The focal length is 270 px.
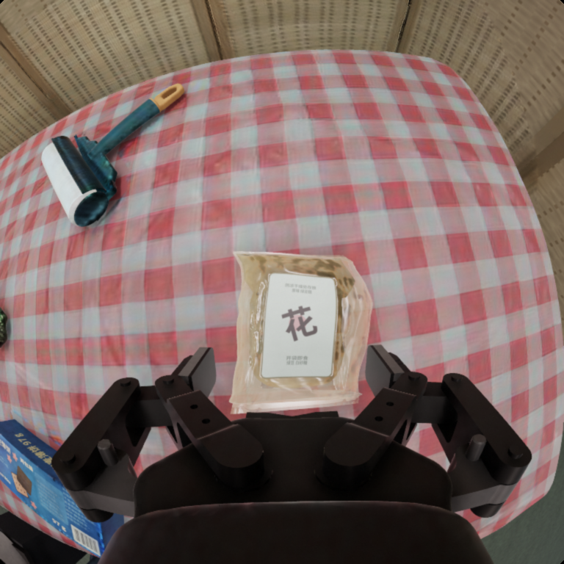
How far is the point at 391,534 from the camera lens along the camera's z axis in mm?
19

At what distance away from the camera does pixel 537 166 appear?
11.94 inches

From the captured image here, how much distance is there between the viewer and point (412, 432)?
0.302ft

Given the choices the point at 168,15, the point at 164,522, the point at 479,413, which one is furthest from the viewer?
the point at 168,15

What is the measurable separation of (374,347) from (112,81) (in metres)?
0.813

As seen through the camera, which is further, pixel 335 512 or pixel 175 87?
pixel 175 87

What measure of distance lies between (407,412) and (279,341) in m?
0.108

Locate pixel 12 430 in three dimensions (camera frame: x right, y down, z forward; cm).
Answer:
(-35.1, 19.4, 19.1)

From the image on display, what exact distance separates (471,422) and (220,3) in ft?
2.368

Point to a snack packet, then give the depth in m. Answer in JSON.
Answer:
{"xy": [324, 305], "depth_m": 0.176}

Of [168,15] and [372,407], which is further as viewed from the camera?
[168,15]

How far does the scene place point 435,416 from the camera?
0.299 ft

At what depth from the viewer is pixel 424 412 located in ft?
0.304

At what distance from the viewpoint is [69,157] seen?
0.237m

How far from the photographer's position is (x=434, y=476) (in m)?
0.049

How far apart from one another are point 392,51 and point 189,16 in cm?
55.3

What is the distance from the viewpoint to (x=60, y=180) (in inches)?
8.92

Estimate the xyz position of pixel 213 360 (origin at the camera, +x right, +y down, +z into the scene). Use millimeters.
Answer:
(-38, 44, 143)
